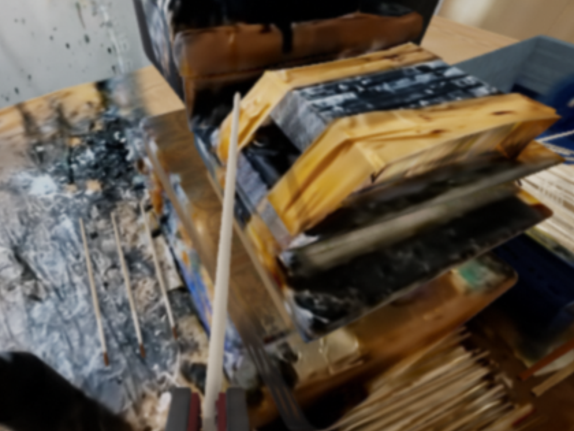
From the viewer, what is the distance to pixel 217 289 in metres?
0.115

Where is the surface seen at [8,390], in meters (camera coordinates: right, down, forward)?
(-0.202, 0.124, 0.193)

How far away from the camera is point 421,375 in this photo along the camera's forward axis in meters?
0.354

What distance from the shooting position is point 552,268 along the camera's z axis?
0.424 meters

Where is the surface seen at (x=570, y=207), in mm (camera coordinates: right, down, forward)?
(364, -12, 566)

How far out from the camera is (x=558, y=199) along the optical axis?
0.554 m

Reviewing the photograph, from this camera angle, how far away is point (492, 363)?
381 millimetres

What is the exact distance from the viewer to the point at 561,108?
68.5 centimetres

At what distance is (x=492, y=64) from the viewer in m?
0.615

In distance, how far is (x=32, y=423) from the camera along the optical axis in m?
0.216

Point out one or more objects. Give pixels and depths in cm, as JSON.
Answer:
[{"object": "thin brown stick", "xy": [403, 387], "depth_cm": 34.1}]
